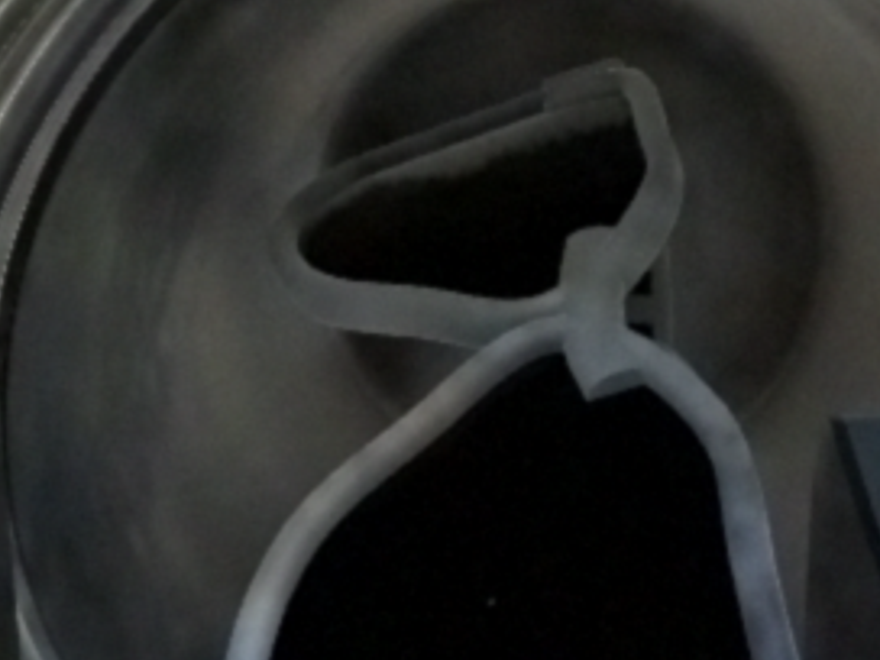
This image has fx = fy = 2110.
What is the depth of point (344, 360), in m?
0.26
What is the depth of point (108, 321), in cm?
17.8
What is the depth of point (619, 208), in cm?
20.6
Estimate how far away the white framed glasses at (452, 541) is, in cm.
17.7
